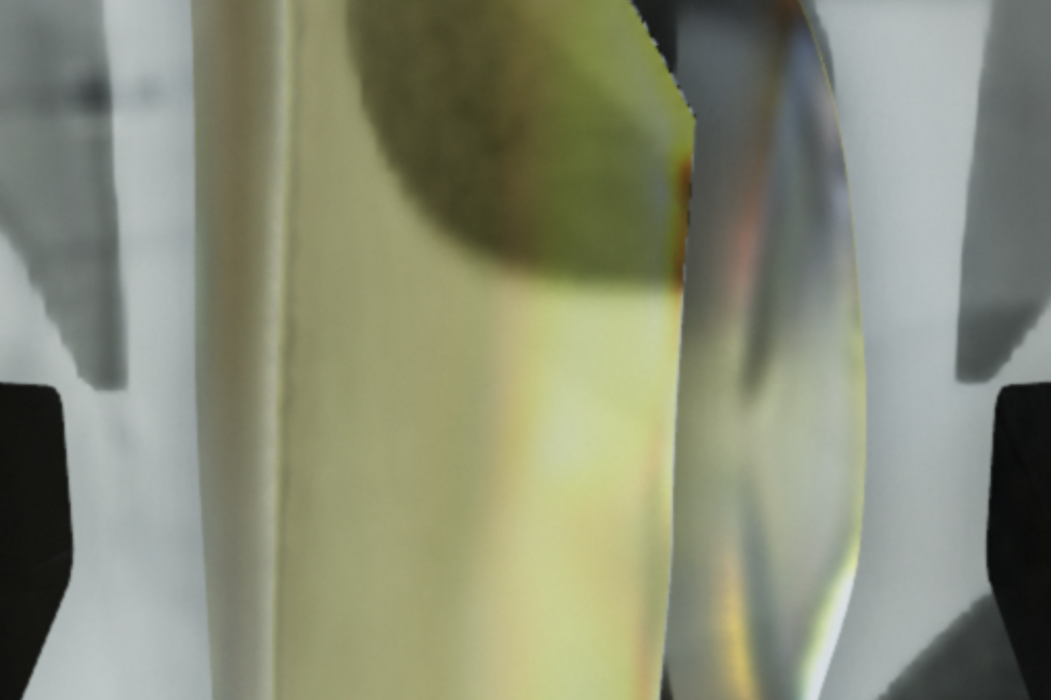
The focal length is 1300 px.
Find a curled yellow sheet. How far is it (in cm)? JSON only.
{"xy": [570, 310], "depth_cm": 8.1}
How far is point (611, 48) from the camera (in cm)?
7.7
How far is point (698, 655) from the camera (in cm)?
10.2
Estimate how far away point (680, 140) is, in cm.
7.8
